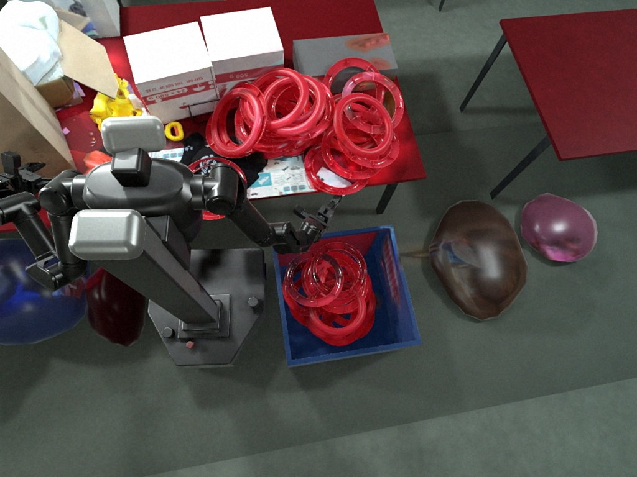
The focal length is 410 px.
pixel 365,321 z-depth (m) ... 2.3
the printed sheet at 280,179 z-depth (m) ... 1.9
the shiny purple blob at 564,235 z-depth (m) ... 2.5
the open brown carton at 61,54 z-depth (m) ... 1.8
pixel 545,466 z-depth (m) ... 2.2
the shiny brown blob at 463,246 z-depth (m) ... 2.5
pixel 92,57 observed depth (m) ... 1.8
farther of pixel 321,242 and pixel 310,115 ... pixel 321,242
